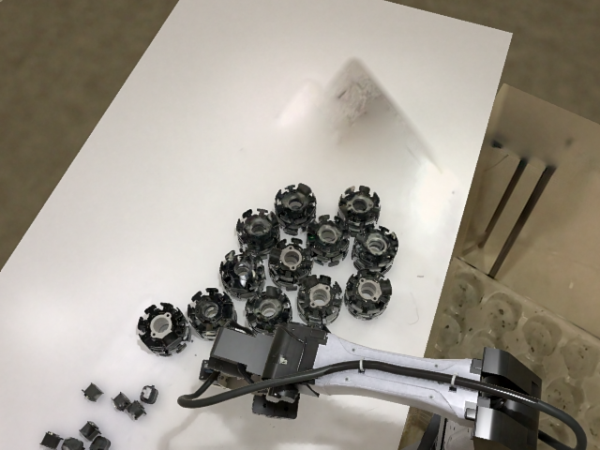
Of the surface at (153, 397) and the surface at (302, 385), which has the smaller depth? The surface at (302, 385).
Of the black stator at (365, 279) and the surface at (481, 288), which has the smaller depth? The black stator at (365, 279).
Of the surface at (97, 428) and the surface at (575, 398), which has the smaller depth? The surface at (97, 428).
